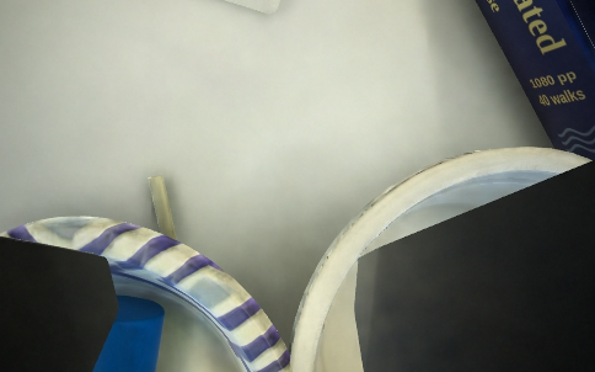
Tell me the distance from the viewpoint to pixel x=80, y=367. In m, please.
It's roughly 0.067 m from the lens.
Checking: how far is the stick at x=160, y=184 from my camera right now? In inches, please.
Roughly 7.4 in from the viewpoint.
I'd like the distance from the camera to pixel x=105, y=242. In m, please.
It's roughly 0.147 m from the lens.
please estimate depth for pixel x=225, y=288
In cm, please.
It's 14.5 cm away.
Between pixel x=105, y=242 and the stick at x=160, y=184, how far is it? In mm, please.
I get 45 mm.
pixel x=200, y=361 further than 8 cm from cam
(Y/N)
Y
